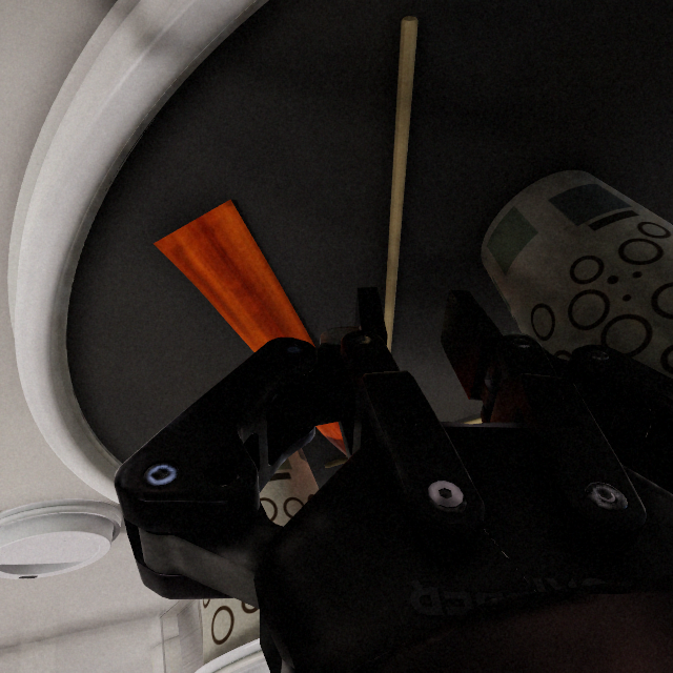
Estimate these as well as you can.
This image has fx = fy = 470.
Before approaching the lid at (89, 537), how far must I move horizontally and vertically to be lined up? Use cm. Digits only. Use signs: + is left and down.
=> [19.1, 19.7]
What's the left-right and up-down distance between where the gripper is pointing and the orange strip at (232, 272)? Use cm. Digits only. Use signs: + is left and down.
=> [6.5, -1.1]
How much further along its pointing direction must the tool tip go to reach the level of the stick at (405, 53)? Use cm. Digits only.
=> 0.7
